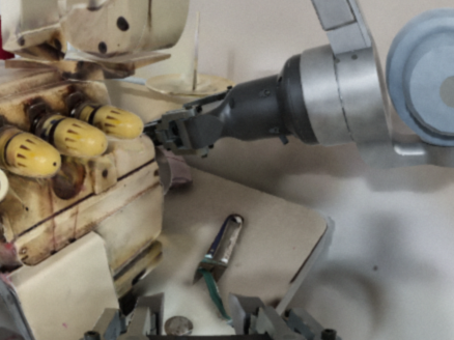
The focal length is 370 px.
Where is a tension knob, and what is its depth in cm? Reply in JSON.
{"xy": [23, 147], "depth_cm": 15.2}
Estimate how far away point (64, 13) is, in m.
0.19
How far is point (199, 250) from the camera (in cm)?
35.3
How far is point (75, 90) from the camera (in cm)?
20.5
